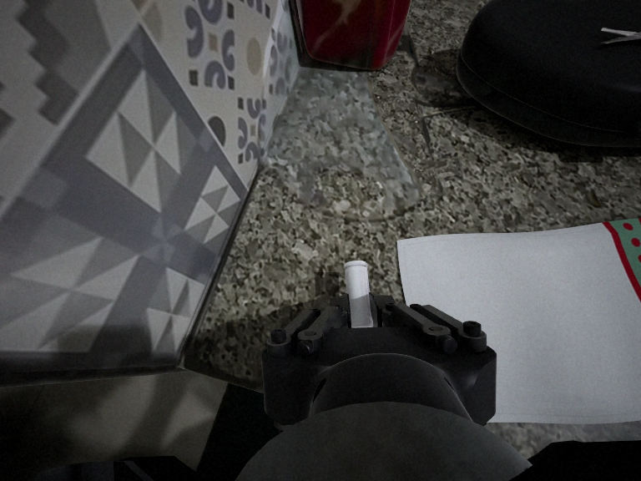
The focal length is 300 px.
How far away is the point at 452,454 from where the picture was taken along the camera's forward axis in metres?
0.04

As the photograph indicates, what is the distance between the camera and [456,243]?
0.874 ft

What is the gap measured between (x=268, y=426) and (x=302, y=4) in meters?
0.98

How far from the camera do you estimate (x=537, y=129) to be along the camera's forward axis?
296 millimetres

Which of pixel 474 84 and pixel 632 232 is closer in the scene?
pixel 632 232

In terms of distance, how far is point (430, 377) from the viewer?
0.08 meters

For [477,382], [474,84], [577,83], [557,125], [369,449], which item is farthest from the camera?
[474,84]

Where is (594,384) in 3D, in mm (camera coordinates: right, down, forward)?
(196, 103, 213)

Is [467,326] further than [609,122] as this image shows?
No

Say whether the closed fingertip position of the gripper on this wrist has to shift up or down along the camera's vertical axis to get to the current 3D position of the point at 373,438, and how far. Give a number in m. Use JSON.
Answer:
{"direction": "up", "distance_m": 0.016}

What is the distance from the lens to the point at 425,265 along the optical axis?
0.26 meters

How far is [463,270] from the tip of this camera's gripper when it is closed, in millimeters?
97

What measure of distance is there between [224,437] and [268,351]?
963 mm

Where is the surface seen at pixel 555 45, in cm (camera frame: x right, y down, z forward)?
(20.0, -16.6, 25.4)

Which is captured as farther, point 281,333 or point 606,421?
point 606,421

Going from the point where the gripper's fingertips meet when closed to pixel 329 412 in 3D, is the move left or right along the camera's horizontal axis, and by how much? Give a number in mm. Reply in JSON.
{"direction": "left", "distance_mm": 28}

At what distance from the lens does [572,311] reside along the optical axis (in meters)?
0.23

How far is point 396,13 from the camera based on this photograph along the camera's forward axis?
304mm

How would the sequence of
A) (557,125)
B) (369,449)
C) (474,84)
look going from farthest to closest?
(474,84), (557,125), (369,449)

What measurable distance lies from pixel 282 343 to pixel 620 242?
0.31m

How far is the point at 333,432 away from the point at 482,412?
0.09 meters

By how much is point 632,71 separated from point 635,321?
19.8cm

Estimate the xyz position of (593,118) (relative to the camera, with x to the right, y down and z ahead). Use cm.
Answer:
(23.4, -10.5, 25.6)

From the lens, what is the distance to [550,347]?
225 millimetres

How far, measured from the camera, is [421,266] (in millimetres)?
263

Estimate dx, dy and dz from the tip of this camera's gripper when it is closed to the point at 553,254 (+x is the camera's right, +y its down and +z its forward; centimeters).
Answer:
(16.6, -3.2, 1.6)

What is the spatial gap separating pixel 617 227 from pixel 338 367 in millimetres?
309
